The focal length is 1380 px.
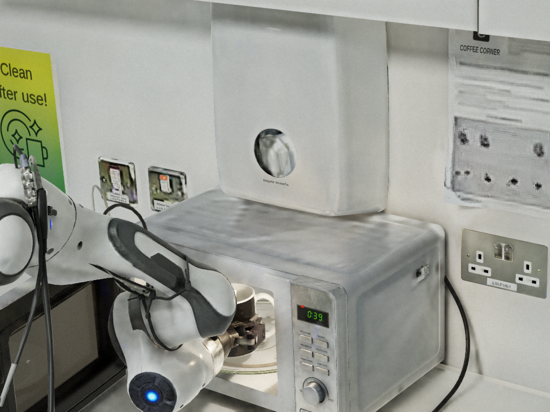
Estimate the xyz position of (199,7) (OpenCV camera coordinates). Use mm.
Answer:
(-126, -332, 2316)

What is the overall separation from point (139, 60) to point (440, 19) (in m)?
0.839

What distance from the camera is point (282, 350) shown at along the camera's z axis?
205.6cm

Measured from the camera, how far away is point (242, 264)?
6.733 ft

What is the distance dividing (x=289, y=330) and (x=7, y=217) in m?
0.595

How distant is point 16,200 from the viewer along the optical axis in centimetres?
162.1

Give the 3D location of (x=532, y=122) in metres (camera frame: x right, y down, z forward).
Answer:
(0.374, -0.122, 2.008)

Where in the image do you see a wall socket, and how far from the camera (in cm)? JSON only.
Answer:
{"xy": [526, 274], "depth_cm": 209.3}

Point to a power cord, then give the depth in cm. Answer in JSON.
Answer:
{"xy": [464, 368], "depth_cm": 215.1}

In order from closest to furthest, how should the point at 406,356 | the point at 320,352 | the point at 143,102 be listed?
the point at 320,352 → the point at 406,356 → the point at 143,102

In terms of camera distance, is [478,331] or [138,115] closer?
[478,331]

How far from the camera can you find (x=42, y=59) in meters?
2.579

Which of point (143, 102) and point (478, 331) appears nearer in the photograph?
point (478, 331)

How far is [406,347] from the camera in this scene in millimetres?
2110

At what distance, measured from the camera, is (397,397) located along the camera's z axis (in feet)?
7.067

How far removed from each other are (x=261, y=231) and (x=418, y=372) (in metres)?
0.329

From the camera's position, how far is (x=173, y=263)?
5.999ft

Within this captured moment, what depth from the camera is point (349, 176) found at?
2115 millimetres

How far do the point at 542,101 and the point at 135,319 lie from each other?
0.659 metres
